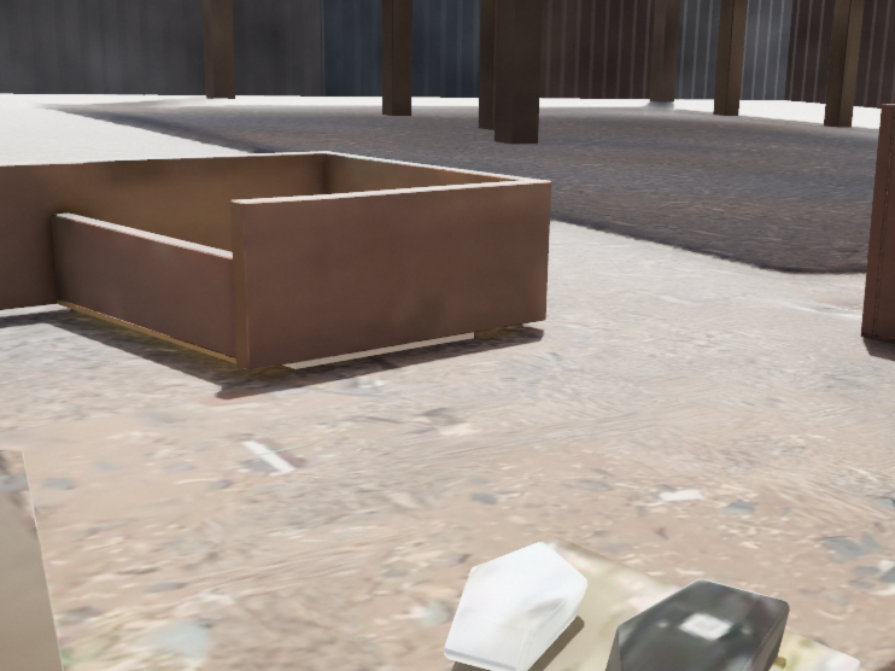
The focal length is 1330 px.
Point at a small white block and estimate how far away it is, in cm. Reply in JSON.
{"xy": [518, 597], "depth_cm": 45.4}
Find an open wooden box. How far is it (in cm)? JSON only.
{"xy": [189, 255], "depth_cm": 104.9}
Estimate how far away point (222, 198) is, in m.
1.32
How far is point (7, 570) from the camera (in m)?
0.61
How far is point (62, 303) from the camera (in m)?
1.22
